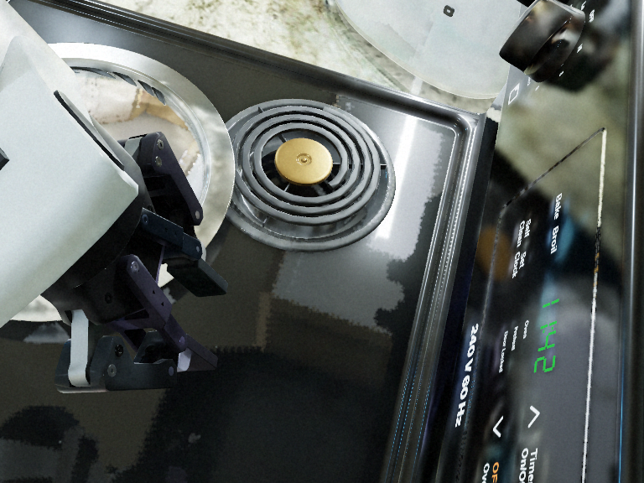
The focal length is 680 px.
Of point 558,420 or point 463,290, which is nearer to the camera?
point 558,420

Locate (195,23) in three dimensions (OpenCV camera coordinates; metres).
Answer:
(-0.158, -0.273, 0.848)

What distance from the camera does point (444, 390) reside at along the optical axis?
20.68 inches

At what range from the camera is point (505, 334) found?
1.237ft

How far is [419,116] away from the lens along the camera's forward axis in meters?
0.739

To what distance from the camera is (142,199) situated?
28.6cm

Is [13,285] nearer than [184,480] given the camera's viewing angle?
Yes

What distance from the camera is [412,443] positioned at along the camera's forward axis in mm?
535

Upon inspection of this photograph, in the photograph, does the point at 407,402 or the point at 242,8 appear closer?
the point at 407,402

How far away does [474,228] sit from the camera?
2.005 feet

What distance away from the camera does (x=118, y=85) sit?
2.213 ft

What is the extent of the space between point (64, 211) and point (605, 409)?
21.8 cm

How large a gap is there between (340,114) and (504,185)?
270mm

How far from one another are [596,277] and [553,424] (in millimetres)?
71

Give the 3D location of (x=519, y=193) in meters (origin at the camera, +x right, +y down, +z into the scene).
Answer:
(0.125, -0.031, 0.440)

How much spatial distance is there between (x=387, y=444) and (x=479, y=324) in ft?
0.583

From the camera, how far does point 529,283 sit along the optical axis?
1.239ft
